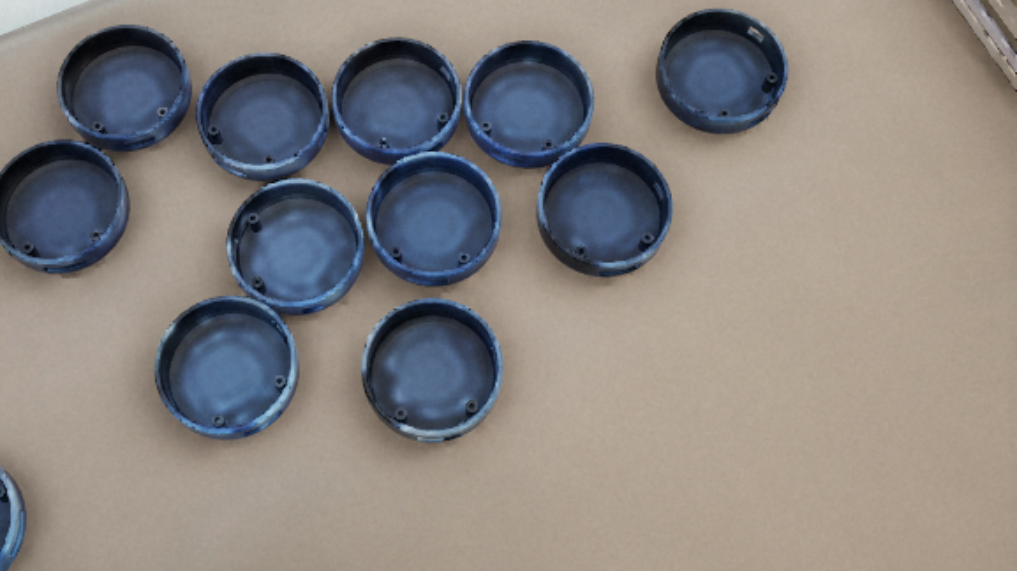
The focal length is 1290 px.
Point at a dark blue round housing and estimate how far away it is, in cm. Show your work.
Location: (117, 85)
Edges: (65, 117), (182, 59)
Size in pixels = √((182 - 65)² + (117 - 59)²) = 131 px
Physical size ≈ 3.0 cm
Depth = focal length · physical size / size in pixels = 1290 · 3.0 / 131 = 29.5 cm
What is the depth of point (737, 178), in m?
0.299
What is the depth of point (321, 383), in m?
0.280
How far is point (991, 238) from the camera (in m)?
0.294
